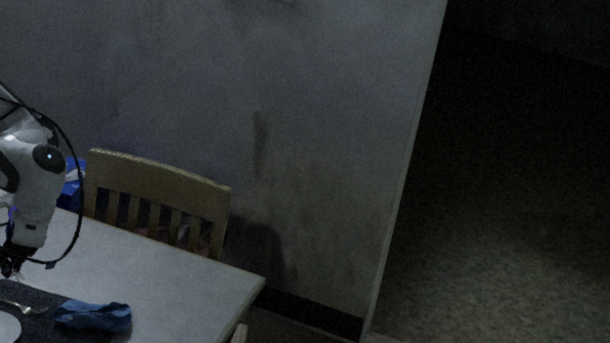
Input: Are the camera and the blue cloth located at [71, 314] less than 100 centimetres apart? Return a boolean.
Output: False
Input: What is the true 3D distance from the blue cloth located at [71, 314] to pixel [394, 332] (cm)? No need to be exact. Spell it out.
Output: One hundred sixty-nine centimetres.
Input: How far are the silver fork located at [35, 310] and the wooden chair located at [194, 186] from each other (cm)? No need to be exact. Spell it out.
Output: Fifty-seven centimetres.
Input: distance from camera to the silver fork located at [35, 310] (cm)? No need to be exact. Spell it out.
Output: Two hundred fifty-two centimetres.
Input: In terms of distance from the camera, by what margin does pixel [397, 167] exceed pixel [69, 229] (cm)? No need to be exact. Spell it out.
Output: Sixty-two centimetres.
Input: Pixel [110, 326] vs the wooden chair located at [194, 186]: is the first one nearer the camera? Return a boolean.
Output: True
